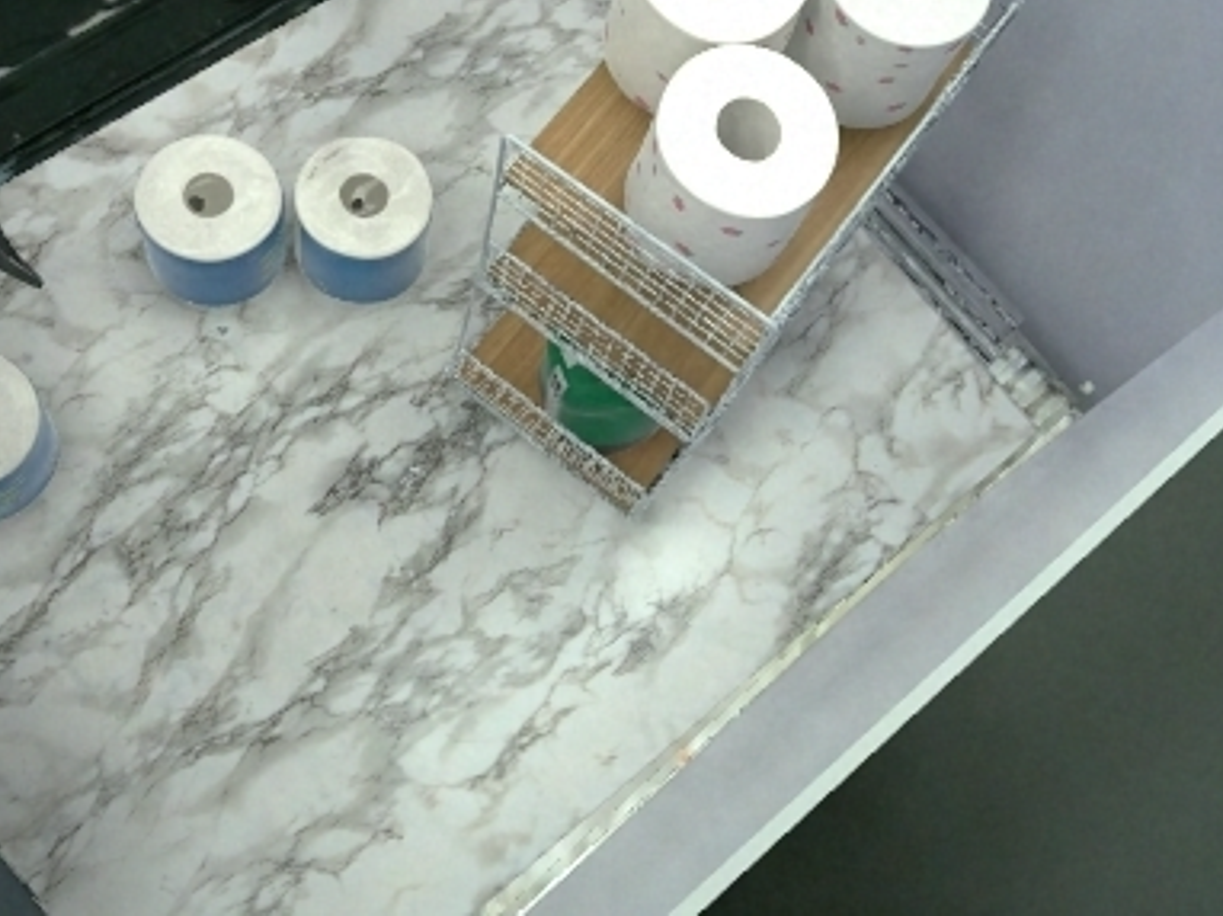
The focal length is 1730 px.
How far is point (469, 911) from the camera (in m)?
1.308
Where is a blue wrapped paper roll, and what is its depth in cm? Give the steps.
Position in the image: (212, 232)
Edge pixels: (209, 134), (209, 306)
Span in the image = 306 - 134 = 172 px
Real span ≈ 14.3 cm
Depth = focal length × real span / span in the image = 1730 × 14.3 / 172 = 143.8 cm
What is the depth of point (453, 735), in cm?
135.2
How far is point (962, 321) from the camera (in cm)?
163.2
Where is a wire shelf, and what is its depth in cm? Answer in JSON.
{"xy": [545, 254], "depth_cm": 124.1}
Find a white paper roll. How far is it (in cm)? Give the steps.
Position in the image: (741, 196)
Edge pixels: (657, 105), (810, 208)
Span in the image = √((810 - 657)² + (208 - 105)²) = 184 px
Real span ≈ 10.5 cm
Depth = focal length × real span / span in the image = 1730 × 10.5 / 184 = 98.7 cm
